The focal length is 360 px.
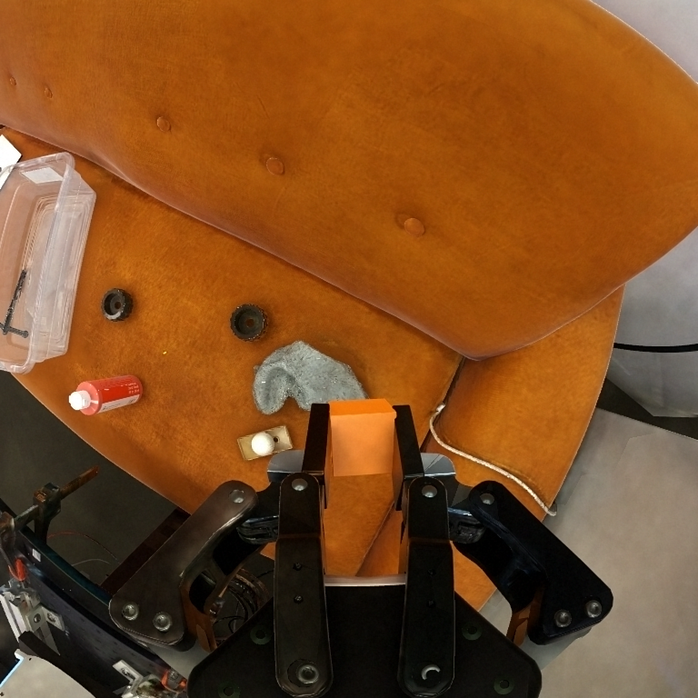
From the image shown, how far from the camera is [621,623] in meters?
0.26

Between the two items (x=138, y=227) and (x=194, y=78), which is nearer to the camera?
(x=194, y=78)

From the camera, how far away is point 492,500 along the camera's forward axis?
0.10 m

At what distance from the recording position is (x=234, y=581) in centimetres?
47.2

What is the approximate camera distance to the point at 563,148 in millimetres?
227

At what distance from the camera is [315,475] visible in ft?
0.36

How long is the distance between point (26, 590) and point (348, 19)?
726 mm

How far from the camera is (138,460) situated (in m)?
0.59

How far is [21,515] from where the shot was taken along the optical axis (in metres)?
0.28

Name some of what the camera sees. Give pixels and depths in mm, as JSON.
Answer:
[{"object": "dark grey t-shaped handle", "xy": [6, 323], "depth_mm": 517}, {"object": "small orange cube", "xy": [366, 443], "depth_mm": 134}, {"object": "black ring", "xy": [246, 312], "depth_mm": 567}, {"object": "red bottle", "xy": [122, 394], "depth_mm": 502}]

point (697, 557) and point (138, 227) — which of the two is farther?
point (138, 227)

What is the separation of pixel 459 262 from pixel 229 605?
1.38m

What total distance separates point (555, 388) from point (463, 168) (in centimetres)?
33.6

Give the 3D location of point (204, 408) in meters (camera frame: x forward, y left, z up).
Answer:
(0.577, 0.247, -0.102)

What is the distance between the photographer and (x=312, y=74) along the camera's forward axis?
0.26 meters

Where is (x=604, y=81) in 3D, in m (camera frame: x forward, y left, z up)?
(0.173, -0.199, 0.208)

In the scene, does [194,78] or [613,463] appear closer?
[194,78]

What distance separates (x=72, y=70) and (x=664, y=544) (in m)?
1.05
